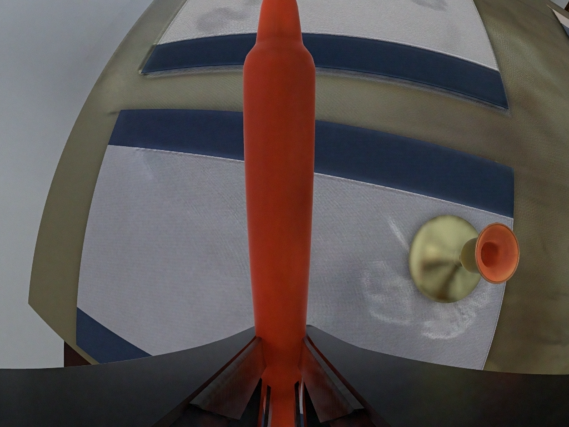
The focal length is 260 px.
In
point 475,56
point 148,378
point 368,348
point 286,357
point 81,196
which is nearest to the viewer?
point 148,378

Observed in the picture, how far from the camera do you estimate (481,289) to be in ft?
0.556

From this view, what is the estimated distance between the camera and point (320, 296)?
0.192m

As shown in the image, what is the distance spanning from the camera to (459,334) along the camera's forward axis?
16.6cm

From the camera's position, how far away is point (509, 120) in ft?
0.641

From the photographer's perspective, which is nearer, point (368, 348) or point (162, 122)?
point (368, 348)

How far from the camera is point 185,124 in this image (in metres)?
0.245

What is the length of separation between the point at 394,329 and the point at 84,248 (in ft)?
1.067

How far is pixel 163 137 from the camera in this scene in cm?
24.7

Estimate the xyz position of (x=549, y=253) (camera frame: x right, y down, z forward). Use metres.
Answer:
(0.260, 0.040, 0.163)

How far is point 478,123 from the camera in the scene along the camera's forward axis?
0.660ft

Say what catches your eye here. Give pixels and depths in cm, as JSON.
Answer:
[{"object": "red candle", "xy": [282, 291], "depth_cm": 4.6}, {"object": "brass candle holder", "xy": [452, 268], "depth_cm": 16.2}]

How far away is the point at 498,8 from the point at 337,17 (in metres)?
0.293

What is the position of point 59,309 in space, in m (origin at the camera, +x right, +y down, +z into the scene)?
(-0.295, 0.126, 0.240)

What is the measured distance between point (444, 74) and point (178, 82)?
0.298m

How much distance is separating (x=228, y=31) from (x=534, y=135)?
14.91 inches

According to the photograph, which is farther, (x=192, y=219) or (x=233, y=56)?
(x=233, y=56)

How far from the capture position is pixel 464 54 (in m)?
0.212
